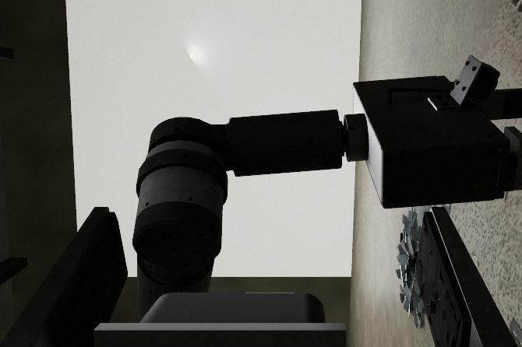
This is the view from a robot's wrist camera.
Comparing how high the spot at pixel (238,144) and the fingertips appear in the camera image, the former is higher.
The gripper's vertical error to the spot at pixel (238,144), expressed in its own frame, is 8.5 centimeters down.
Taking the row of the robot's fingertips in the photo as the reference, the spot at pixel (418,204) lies above it.
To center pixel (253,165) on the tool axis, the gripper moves 2.6 centimeters left and 10.2 centimeters down.
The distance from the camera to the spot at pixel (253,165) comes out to 41.2 centimeters.
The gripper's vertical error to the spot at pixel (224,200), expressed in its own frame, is 12.4 centimeters down.
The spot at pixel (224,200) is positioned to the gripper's left.
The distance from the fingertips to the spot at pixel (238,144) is 25.1 centimeters.
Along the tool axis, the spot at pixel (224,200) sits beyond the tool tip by 21.6 centimeters.
